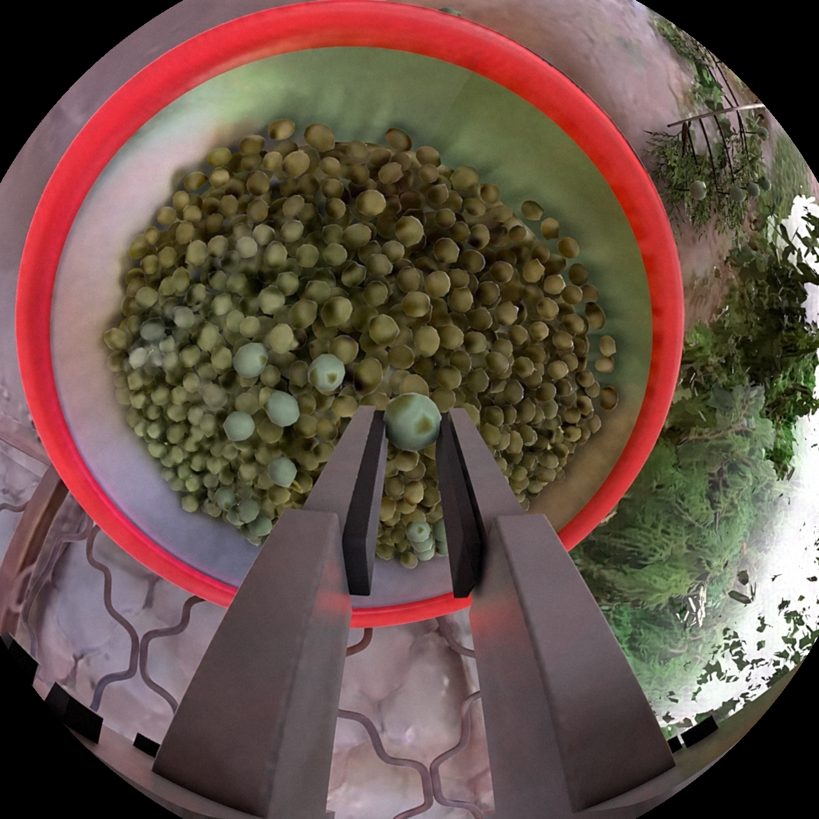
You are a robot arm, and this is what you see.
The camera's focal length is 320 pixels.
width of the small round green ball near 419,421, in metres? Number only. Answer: 0.013
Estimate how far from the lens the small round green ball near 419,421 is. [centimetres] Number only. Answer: 6.7
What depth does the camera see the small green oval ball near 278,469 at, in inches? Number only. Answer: 5.3
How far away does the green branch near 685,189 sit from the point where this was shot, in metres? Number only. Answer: 0.135
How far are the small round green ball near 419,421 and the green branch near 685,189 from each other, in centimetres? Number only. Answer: 27.0
